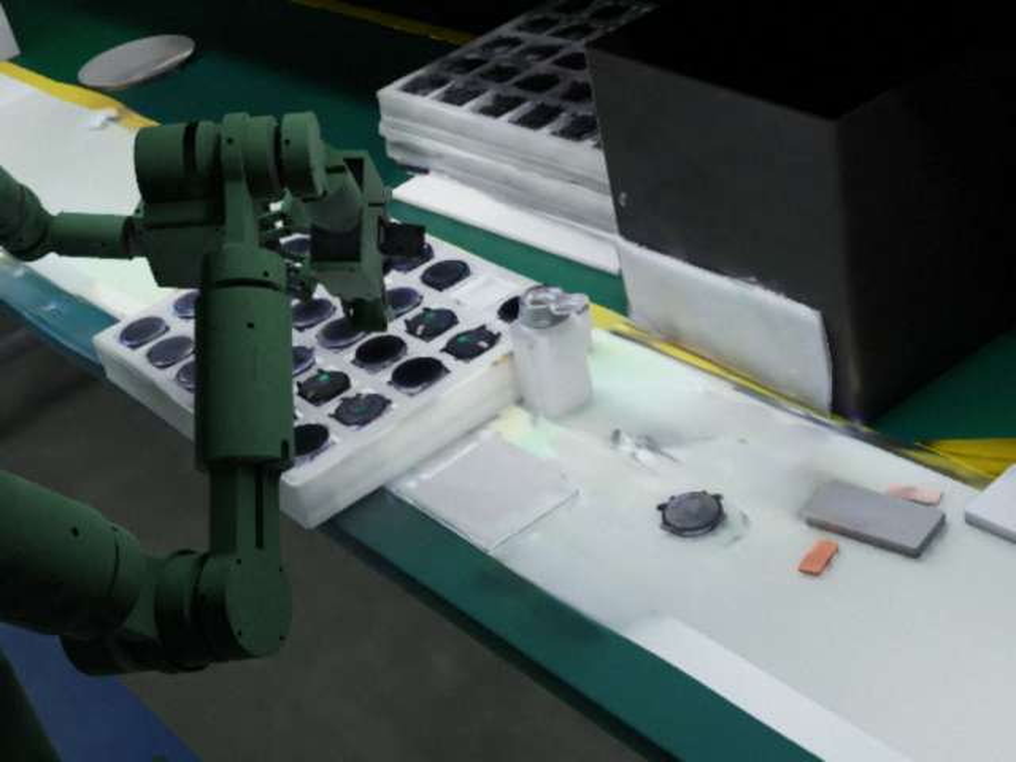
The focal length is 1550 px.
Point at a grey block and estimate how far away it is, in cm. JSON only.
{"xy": [877, 524], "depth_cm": 120.7}
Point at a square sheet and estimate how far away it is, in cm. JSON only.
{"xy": [480, 480], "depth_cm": 137.2}
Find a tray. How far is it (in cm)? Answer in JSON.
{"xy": [427, 126], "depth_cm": 184.9}
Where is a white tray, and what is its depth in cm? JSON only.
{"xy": [432, 410], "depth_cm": 140.8}
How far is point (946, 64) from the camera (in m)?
1.224
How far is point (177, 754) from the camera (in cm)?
224.7
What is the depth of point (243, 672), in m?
2.368
